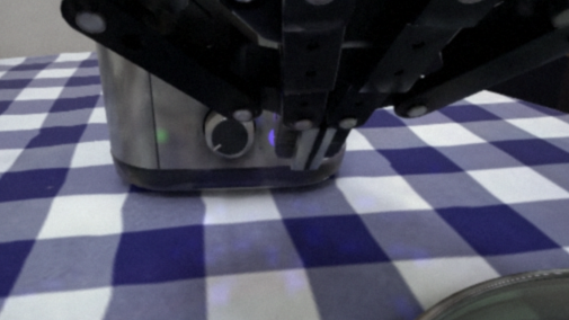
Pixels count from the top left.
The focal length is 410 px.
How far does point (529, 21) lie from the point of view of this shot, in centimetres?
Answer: 10.2
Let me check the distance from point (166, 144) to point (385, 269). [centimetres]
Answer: 13.0
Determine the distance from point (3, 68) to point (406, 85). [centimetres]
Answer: 55.8
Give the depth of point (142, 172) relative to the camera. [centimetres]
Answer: 22.9
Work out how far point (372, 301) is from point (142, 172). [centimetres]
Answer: 14.0
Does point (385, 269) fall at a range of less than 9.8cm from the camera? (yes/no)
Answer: no
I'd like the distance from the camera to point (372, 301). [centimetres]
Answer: 17.4
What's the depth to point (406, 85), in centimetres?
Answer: 10.3
